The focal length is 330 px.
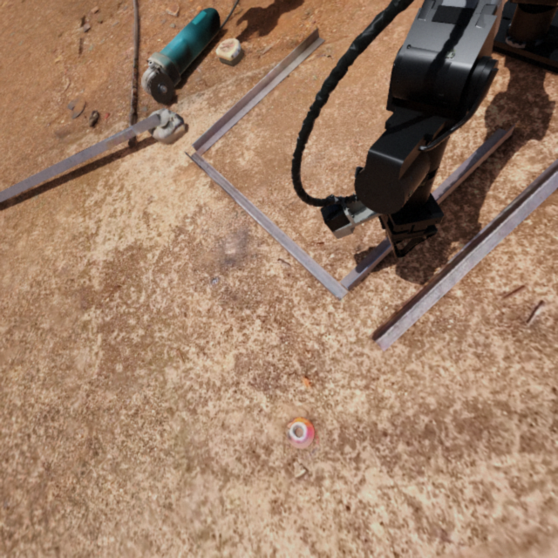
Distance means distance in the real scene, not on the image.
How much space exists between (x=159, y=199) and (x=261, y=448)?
596 mm

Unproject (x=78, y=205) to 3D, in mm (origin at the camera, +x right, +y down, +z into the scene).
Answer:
(-537, -197, 879)

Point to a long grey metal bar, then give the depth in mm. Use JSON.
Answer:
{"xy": [136, 131], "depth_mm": 837}

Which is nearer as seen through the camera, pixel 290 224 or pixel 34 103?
pixel 290 224

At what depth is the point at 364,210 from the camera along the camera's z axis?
0.445m

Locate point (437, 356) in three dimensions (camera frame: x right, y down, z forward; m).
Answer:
(0.243, 0.119, 0.505)

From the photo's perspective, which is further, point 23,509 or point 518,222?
point 23,509

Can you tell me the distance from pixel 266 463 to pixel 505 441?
0.345 meters

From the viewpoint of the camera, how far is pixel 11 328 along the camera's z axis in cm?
79.7

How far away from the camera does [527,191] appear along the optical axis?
54.1 centimetres

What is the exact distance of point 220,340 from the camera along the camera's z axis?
622 millimetres

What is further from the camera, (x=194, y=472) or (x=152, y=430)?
(x=152, y=430)

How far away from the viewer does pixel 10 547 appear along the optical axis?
0.607 meters

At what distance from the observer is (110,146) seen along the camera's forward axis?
2.814 ft

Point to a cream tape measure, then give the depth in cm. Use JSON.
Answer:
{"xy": [227, 51], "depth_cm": 86.6}

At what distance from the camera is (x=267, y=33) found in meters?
0.887

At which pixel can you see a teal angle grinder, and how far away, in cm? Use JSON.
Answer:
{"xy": [201, 32], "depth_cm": 89.6}

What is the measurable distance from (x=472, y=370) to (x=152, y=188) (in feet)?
2.541

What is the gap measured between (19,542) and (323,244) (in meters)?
0.786

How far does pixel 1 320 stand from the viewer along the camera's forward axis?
2.679ft
